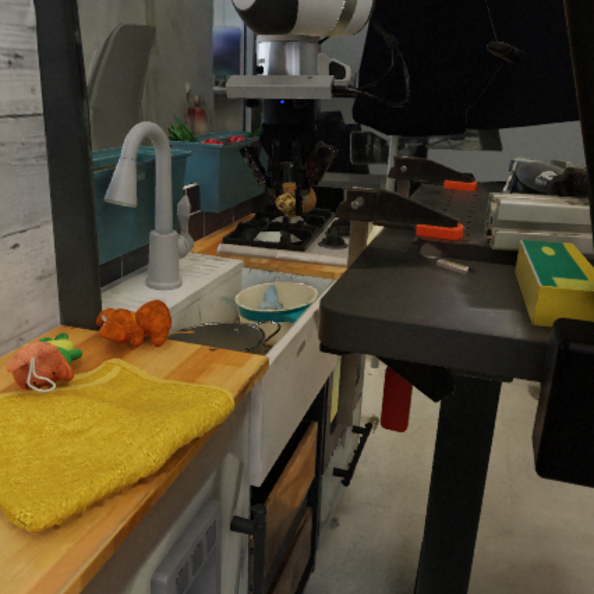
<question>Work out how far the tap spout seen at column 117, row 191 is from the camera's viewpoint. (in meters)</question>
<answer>0.730</answer>
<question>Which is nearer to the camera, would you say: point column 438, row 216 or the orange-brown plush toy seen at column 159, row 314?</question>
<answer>point column 438, row 216</answer>
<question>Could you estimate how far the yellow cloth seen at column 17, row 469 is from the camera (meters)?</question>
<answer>0.448</answer>
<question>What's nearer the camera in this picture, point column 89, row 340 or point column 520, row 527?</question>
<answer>point column 89, row 340</answer>
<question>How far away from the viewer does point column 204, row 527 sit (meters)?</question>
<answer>0.562</answer>
